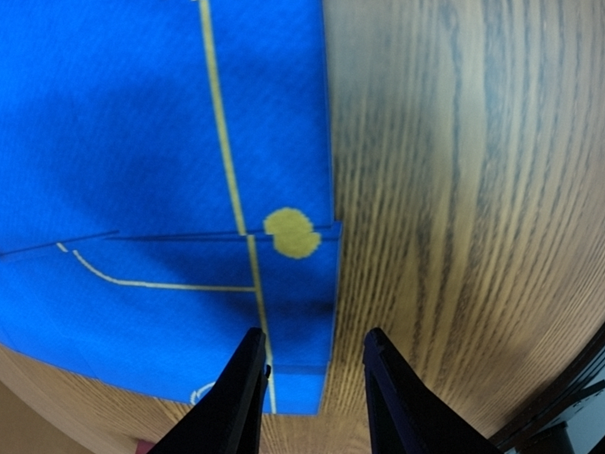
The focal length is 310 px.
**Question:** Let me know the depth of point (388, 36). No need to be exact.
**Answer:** 3 inches

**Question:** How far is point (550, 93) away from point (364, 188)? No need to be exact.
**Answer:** 3 inches

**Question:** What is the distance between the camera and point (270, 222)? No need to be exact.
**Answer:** 4 inches

